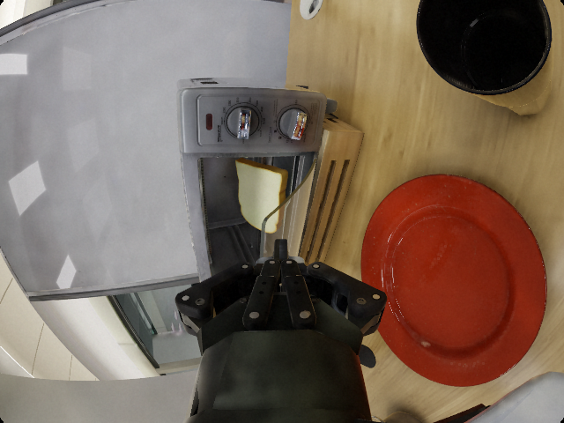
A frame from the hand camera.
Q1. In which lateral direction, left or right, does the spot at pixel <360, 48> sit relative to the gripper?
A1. Right.

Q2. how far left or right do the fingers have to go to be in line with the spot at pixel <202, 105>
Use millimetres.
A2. 87 millimetres left.

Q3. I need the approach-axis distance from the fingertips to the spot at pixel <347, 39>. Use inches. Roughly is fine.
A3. 7 inches.

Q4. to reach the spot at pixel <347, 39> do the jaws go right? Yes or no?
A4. Yes.

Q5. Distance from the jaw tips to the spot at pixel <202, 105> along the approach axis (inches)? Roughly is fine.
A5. 3 inches.

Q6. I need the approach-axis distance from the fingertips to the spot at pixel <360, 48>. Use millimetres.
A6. 158 millimetres.

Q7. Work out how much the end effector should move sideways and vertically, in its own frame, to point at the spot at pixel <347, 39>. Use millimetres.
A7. 103 millimetres right / 254 millimetres up.

